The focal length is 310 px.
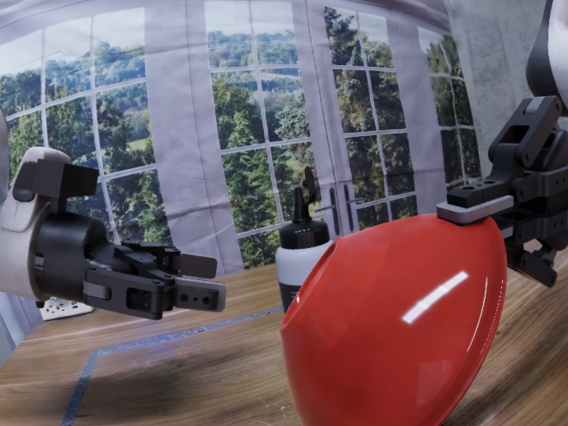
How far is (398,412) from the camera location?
0.082 metres

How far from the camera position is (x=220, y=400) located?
0.903 ft

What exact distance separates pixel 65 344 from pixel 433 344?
1.922ft

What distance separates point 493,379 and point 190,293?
28.3 cm

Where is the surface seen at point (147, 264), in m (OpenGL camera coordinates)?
(-0.102, -0.036, -0.212)

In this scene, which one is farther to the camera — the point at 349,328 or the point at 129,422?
the point at 129,422

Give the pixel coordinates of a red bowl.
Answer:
(349, 354)

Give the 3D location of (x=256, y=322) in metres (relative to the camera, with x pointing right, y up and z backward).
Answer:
(-0.045, -0.167, -0.451)

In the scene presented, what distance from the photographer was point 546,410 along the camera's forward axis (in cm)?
14.9

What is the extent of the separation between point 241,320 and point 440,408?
0.425 metres

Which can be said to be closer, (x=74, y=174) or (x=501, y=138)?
(x=501, y=138)

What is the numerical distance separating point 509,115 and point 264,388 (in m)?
1.140

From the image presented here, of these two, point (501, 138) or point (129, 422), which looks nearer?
point (501, 138)

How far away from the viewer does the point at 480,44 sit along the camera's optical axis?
90.0cm

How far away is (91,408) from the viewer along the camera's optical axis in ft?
0.854

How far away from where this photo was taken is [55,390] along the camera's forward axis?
0.941 feet

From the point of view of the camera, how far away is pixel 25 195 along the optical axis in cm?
18.3

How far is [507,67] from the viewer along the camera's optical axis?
81.3 centimetres
